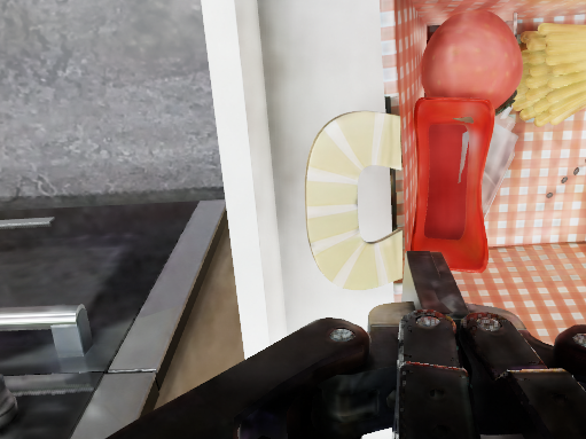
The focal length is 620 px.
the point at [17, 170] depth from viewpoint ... 113 cm
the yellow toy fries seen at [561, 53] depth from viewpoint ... 31 cm
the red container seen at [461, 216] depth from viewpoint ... 33 cm
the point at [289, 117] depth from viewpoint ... 35 cm
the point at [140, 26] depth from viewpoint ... 103 cm
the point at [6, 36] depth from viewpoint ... 105 cm
